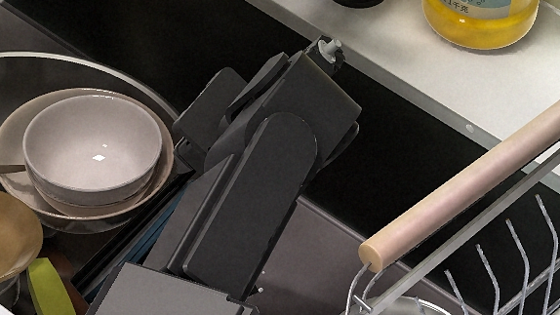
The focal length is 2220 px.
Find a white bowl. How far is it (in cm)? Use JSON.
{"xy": [115, 152], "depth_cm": 185.2}
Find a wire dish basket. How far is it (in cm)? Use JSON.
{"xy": [453, 198], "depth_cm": 135.8}
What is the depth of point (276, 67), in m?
1.500
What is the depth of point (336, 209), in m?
1.849
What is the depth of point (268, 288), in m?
1.799
